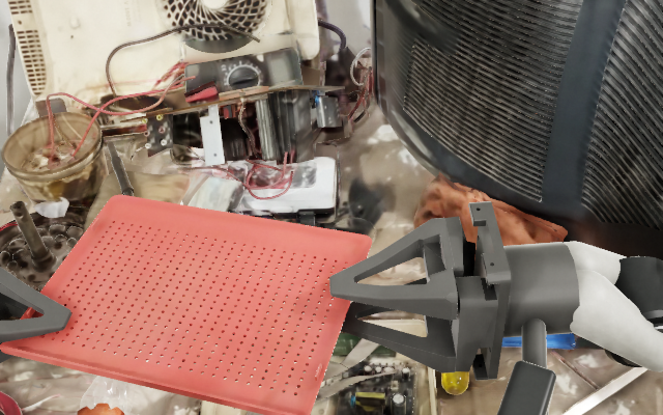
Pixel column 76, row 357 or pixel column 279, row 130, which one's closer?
pixel column 76, row 357
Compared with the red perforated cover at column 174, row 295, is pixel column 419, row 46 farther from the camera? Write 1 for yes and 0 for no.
1
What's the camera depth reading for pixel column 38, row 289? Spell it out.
seven hundred seventy-three millimetres
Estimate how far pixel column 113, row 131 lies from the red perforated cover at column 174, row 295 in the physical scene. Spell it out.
five hundred seventy-one millimetres
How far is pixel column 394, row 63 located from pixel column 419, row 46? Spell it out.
sixty-six millimetres
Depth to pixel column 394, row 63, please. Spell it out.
eight hundred sixty-six millimetres
